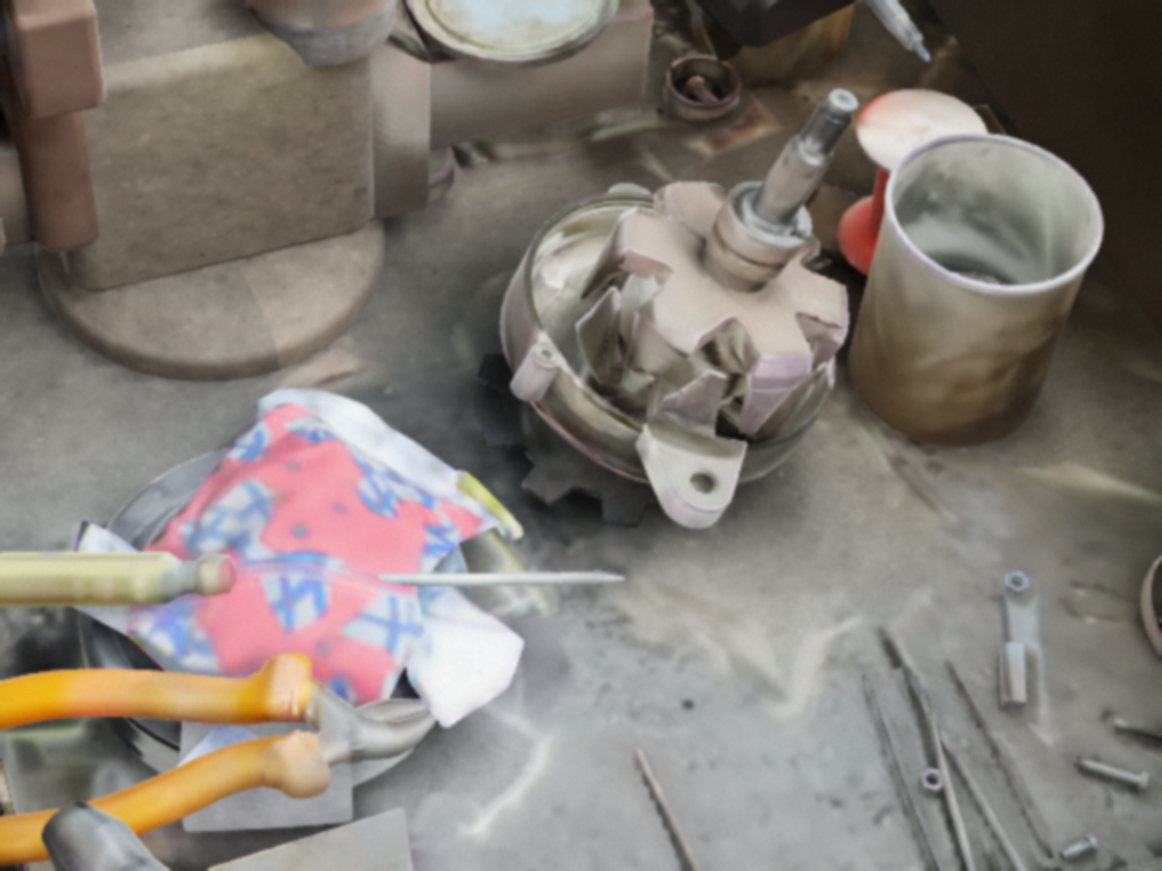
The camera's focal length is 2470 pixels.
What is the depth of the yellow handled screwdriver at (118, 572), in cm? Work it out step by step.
Physical size ≈ 1.9 cm
Opposite edges: (118, 551), (118, 605)
Size in pixels = 605 - 551 = 54 px
Distance from the camera = focal length * physical size / size in pixels = 2470 * 1.9 / 54 = 86.9 cm
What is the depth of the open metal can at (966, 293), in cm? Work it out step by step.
Physical size ≈ 13.0 cm
Opposite edges: (918, 440), (1018, 139)
Size in pixels = sqrt((1018 - 918)^2 + (440 - 139)^2) = 317 px
Distance from the camera = focal length * physical size / size in pixels = 2470 * 13.0 / 317 = 101.3 cm
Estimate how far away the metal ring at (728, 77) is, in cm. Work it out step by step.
Physical size ≈ 3.4 cm
Opposite edges: (664, 83), (738, 93)
Size in pixels = sqrt((738 - 664)^2 + (93 - 83)^2) = 75 px
Distance from the camera = focal length * physical size / size in pixels = 2470 * 3.4 / 75 = 112.0 cm
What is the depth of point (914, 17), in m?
1.20
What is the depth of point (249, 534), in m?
0.91
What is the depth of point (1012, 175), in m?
1.01
